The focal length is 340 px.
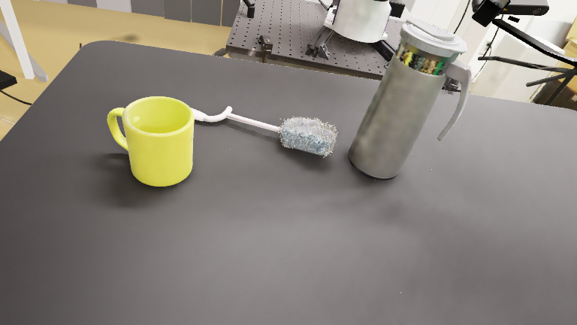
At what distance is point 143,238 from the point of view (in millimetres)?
417

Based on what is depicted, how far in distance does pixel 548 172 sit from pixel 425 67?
0.453 m

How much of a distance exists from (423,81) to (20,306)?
1.721ft

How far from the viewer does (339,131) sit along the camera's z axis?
66.6cm

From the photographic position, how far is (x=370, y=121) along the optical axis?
53.7 cm

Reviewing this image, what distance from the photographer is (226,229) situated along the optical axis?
0.451 metres

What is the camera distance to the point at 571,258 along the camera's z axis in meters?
0.534

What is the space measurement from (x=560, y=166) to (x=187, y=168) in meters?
0.756

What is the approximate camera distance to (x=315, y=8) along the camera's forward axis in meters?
1.189

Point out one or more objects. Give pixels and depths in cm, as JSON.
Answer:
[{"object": "yellow-green mug", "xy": [171, 137], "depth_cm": 42.6}, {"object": "gray pitcher", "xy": [407, 88], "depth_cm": 47.5}, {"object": "scrubber brush", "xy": [303, 134], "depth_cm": 55.4}]

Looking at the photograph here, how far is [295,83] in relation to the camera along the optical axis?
0.770 meters

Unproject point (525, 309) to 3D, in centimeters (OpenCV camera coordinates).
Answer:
(30.9, 19.1, 44.9)

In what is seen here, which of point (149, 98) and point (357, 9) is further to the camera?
point (357, 9)

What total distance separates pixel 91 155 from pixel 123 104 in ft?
0.444

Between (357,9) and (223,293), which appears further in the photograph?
(357,9)

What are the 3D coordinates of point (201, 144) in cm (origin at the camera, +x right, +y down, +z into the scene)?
(-14.1, -2.9, 56.2)

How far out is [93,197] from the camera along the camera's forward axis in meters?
0.447

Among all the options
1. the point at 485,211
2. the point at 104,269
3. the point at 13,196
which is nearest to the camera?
the point at 104,269
